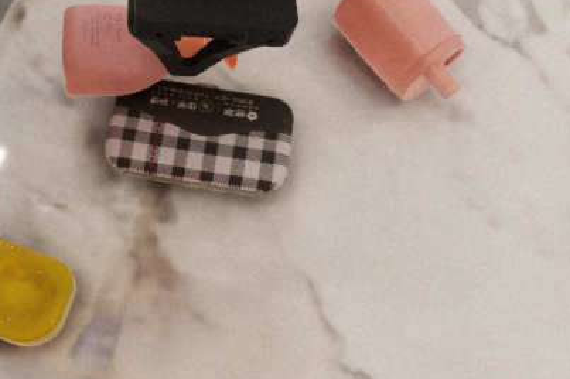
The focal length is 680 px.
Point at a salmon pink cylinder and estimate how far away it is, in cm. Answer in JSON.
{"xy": [416, 53], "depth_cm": 38.5}
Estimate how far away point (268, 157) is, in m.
0.366
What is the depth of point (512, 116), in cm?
43.3
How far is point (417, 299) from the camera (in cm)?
36.1
